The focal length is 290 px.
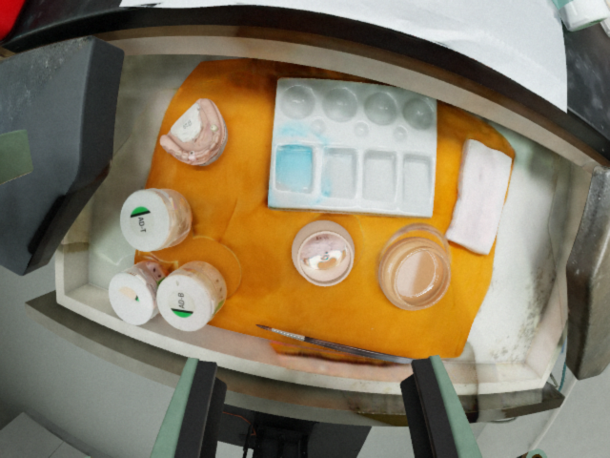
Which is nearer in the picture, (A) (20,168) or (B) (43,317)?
(A) (20,168)

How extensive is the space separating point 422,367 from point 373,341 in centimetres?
22.2

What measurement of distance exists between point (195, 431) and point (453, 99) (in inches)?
9.40

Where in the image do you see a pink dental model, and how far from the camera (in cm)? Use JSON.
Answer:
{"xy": [201, 137], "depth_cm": 25.0}

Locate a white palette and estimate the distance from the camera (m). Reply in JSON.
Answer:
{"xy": [389, 146], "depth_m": 0.261}

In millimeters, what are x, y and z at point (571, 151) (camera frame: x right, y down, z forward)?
(233, -68, 167)

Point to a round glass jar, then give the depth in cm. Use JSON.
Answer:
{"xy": [412, 268], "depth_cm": 28.5}

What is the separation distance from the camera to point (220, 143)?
254mm

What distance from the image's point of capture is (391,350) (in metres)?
0.304

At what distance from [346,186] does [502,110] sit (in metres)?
0.156

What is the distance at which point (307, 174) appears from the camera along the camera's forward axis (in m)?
0.268

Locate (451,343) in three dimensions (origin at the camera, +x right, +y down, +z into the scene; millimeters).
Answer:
(181, 141, 304)

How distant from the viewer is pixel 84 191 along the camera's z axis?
16.9cm

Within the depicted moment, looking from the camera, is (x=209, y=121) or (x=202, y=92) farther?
(x=202, y=92)

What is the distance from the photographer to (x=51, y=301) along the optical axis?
0.840 feet

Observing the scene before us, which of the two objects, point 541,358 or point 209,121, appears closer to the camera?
point 209,121

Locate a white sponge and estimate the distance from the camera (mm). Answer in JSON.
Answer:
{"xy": [477, 175], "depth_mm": 273}

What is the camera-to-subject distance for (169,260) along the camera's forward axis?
0.963 ft

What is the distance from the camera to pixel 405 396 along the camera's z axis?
0.102 meters

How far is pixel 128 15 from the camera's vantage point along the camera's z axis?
11.1 cm

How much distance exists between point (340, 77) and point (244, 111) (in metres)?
0.108
